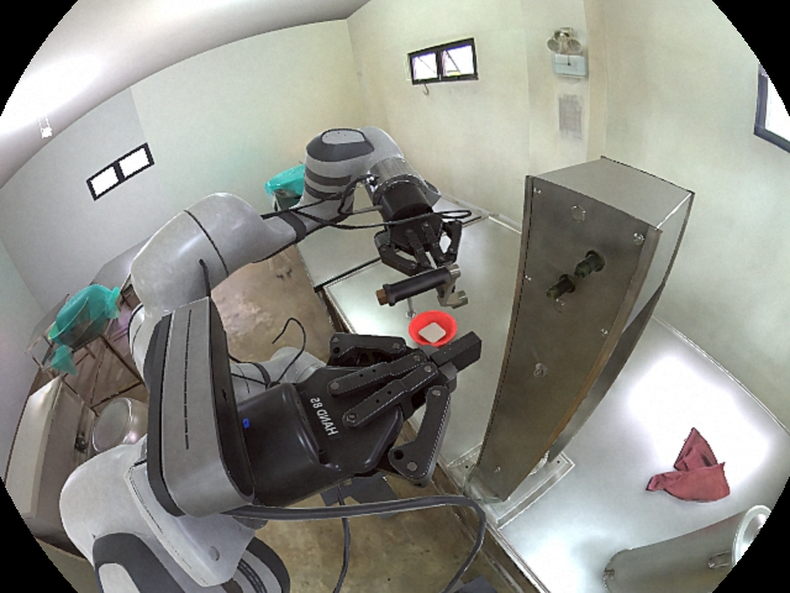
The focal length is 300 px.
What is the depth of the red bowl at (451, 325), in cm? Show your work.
Physical size ≈ 17.3 cm
Edges: (408, 328), (456, 328)
Apparent size = 456 − 408 = 48 px
Distance = focal length × physical size ÷ apparent size = 300 × 17.3 ÷ 48 = 108.1 cm
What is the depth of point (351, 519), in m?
1.247
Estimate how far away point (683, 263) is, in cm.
125.3
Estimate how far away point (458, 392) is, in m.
0.915
